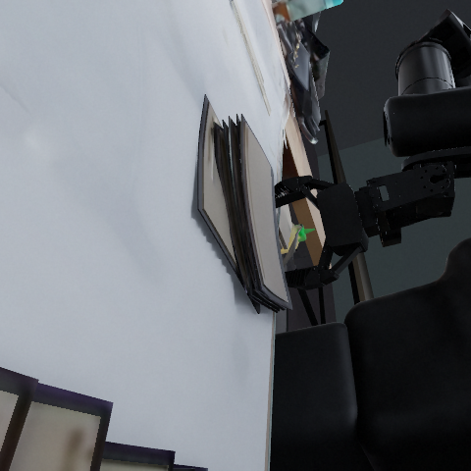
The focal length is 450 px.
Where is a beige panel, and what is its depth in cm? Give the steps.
Position in the image: (265, 249)
Edge pixels: (250, 126), (274, 302)
Apparent size = √((274 − 250)² + (302 − 126)²) = 178 px
True size ≈ 18.7 cm
Depth = focal length × true size ÷ apparent size = 450 × 18.7 ÷ 178 = 47.3 cm
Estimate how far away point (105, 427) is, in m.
0.165
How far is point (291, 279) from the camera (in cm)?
57.3
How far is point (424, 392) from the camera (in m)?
0.492
